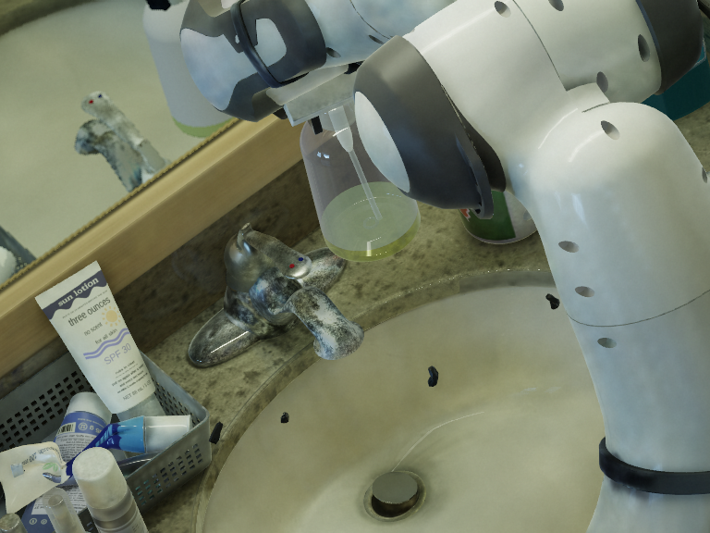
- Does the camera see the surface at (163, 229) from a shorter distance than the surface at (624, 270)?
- No.
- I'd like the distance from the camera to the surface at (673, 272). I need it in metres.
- Around 1.88 meters.
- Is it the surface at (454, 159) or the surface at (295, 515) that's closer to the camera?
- The surface at (454, 159).
